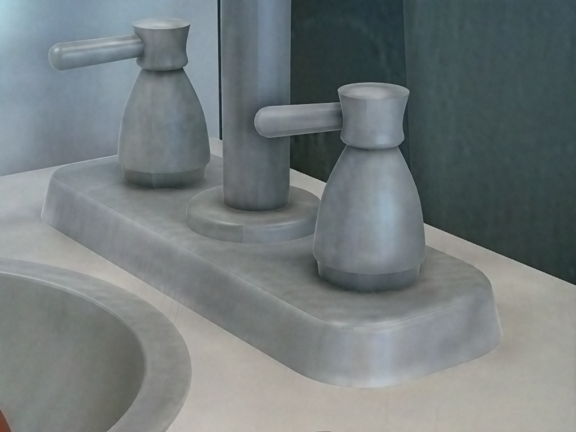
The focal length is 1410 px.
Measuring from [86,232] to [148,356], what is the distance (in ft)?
0.277

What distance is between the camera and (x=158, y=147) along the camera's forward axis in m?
0.414

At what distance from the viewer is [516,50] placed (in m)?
0.467

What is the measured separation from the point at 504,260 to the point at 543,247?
76mm

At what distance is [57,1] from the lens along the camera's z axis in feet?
1.558

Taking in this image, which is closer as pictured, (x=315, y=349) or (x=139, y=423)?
(x=139, y=423)

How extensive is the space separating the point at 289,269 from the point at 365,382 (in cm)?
4.3

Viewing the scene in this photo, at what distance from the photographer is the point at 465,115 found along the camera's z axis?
49.5 centimetres

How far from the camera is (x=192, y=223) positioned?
1.262 ft

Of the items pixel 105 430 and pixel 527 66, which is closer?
pixel 105 430

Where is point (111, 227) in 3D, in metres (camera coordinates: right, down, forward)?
(-0.051, 0.003, 0.405)

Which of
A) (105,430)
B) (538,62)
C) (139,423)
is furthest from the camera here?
(538,62)

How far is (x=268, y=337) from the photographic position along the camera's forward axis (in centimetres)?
34.5

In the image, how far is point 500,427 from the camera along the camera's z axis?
310 mm

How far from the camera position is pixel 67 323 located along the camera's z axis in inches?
15.04

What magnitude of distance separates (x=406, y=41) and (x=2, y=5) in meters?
0.146

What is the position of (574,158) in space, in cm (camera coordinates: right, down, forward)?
(9.3, -1.9, 45.7)

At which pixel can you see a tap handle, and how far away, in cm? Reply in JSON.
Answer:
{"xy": [376, 199], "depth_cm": 33.7}
